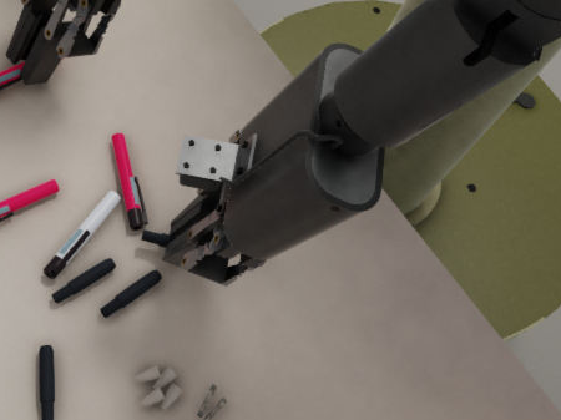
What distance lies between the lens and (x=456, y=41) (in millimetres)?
317

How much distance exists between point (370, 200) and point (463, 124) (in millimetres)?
520

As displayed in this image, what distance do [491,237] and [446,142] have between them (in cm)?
26.2

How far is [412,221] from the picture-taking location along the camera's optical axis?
1.101 meters

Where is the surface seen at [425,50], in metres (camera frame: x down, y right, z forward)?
(-0.066, 0.059, 0.329)

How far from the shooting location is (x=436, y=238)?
1.113m

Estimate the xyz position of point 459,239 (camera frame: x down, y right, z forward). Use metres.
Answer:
(0.037, 0.237, 1.121)

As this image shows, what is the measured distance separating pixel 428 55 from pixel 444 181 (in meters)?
0.846

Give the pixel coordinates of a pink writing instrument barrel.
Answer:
[21, 201]

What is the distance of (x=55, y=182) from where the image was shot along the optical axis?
57.6cm

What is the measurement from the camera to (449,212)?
1137 millimetres

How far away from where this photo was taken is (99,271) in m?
0.556

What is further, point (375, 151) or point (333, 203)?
point (375, 151)

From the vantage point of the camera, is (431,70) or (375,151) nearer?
(431,70)

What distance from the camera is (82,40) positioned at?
57.6 cm

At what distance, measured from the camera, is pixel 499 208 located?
116.0 cm

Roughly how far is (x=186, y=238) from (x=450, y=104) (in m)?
0.240

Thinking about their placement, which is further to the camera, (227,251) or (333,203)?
(227,251)
